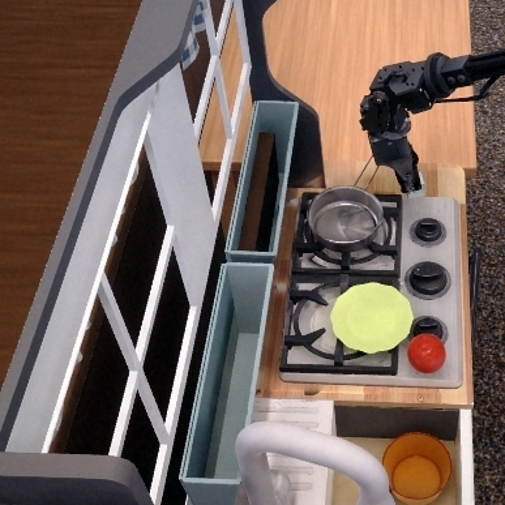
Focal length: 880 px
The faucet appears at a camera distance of 28.3 in.
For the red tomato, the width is 1.7 in.
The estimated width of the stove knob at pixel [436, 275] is 1.9 in.
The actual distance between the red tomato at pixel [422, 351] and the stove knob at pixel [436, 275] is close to 5.0 in.
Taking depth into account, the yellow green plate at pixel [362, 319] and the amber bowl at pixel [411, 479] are 7.9 in apart.
